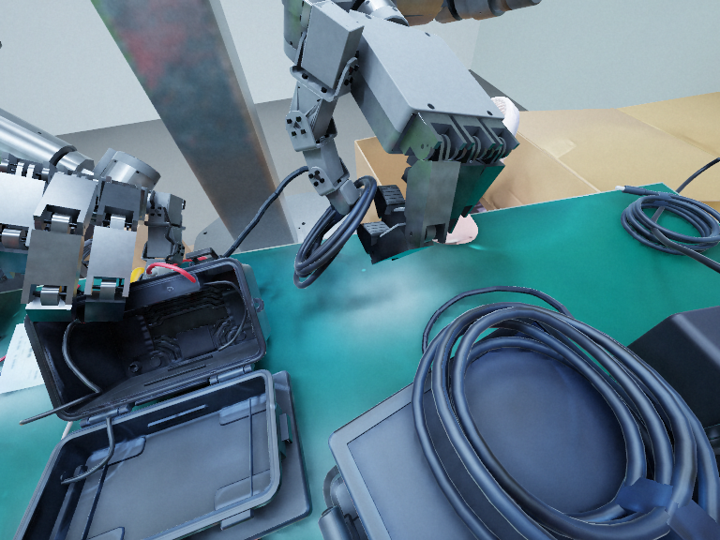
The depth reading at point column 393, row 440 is 0.148 m.
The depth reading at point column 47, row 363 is 0.231 m.
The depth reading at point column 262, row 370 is 0.253 m.
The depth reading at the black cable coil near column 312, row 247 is 0.321 m.
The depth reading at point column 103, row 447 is 0.241 m.
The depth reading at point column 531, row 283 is 0.357 m.
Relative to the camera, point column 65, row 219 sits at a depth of 0.204 m.
